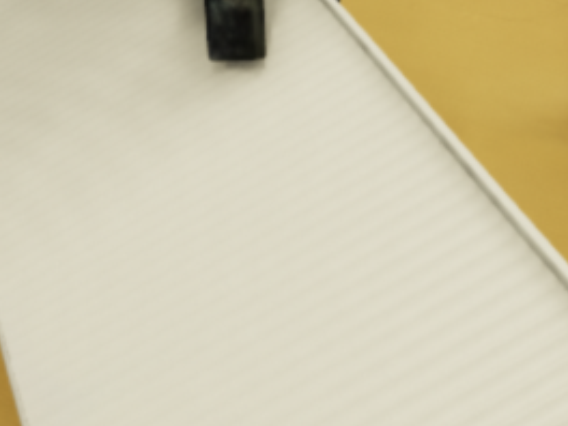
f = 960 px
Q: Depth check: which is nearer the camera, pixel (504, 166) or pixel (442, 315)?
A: pixel (442, 315)
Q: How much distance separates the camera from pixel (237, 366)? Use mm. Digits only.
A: 280
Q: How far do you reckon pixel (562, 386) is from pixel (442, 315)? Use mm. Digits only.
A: 36
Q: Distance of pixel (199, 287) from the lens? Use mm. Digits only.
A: 301
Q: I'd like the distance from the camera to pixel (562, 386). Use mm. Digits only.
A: 250
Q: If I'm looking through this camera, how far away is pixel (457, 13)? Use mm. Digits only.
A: 970
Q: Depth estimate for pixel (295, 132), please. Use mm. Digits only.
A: 325
